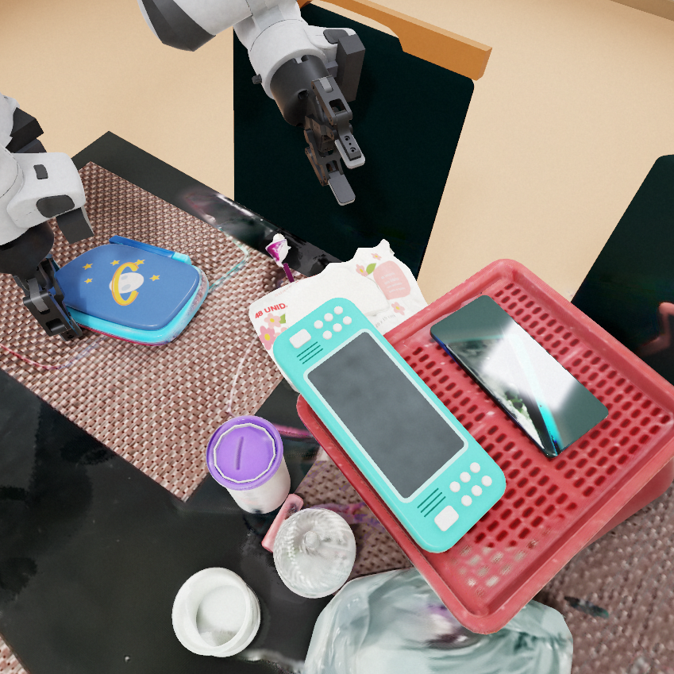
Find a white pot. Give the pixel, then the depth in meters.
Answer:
(229, 606), 0.532 meters

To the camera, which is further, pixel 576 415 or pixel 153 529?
pixel 153 529

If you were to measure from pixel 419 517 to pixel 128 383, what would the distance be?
0.39 metres

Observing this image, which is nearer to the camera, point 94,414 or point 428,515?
point 428,515

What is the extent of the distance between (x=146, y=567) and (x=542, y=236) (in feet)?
5.12

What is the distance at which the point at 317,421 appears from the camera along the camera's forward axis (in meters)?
0.50

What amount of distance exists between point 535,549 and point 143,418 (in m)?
0.42

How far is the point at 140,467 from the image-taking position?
23.90 inches

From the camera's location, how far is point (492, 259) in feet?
5.67

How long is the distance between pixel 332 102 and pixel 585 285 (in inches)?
16.84

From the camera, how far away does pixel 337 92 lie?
63.9 cm

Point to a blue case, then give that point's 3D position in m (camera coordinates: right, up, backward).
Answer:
[107, 297], at (-0.267, 0.046, -0.673)

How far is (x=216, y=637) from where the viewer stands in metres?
0.52

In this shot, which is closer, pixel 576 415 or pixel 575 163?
pixel 576 415

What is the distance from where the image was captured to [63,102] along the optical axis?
215.6cm

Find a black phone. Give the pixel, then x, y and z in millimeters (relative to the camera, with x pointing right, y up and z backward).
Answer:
(487, 359), at (139, -20, -525)

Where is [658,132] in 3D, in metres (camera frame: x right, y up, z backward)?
(1.136, 0.724, -2.002)

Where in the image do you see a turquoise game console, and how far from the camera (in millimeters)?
(451,482), 442 millimeters

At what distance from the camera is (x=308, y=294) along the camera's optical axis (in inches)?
27.32

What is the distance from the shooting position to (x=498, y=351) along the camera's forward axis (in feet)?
1.74

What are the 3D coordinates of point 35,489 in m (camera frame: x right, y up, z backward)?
(-0.311, -0.157, -0.599)
